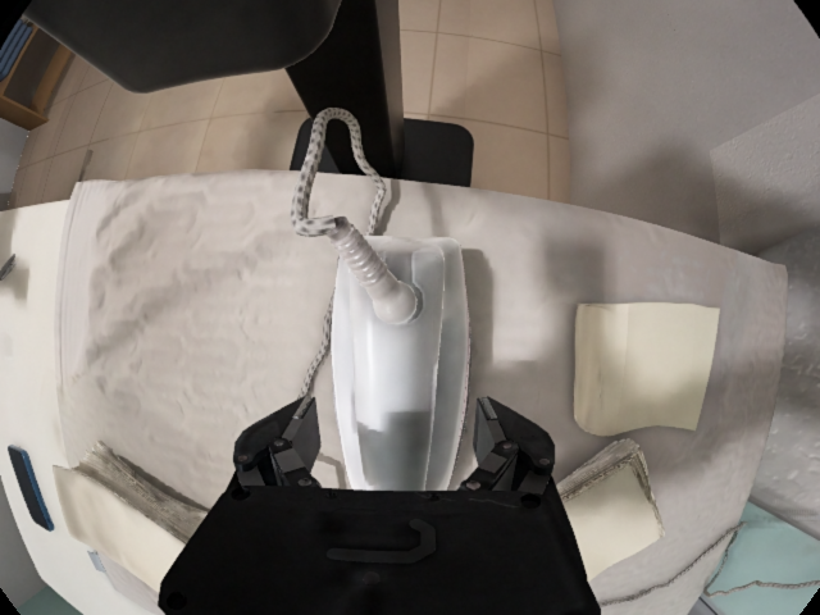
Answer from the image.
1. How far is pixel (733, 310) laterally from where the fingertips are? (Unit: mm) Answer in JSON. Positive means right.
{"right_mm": 355}
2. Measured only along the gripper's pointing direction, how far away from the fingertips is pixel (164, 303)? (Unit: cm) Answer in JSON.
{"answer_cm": 9.6}
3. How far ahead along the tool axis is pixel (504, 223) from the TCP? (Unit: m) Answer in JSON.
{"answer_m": 0.111}
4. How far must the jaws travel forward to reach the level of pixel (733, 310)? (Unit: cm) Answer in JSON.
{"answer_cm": 9.6}
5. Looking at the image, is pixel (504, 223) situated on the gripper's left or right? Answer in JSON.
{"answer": "right"}
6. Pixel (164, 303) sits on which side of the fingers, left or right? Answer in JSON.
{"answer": "left"}
